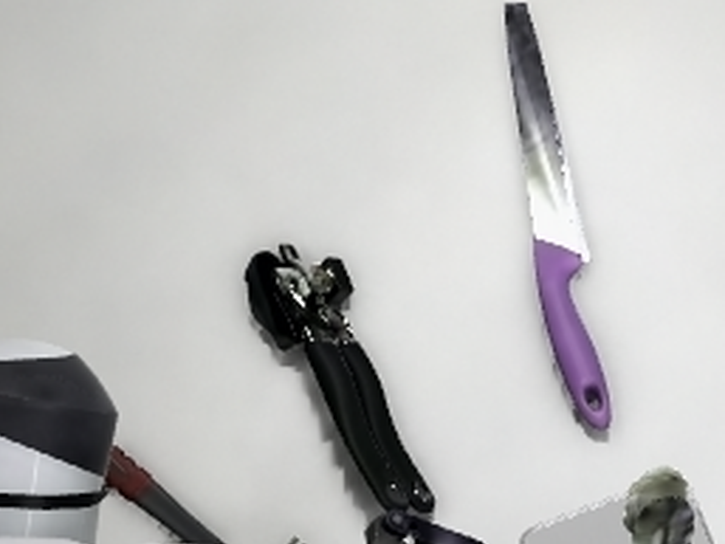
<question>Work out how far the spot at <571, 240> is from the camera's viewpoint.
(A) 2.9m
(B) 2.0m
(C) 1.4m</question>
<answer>(C) 1.4m</answer>
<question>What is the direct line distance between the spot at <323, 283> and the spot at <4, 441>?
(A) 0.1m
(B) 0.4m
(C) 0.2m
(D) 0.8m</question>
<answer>(B) 0.4m</answer>
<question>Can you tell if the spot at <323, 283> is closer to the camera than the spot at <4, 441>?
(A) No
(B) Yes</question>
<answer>(A) No</answer>
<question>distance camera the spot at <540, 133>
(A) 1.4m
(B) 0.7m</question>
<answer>(A) 1.4m</answer>
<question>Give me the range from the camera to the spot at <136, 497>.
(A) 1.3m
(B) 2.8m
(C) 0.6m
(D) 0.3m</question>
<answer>(A) 1.3m</answer>
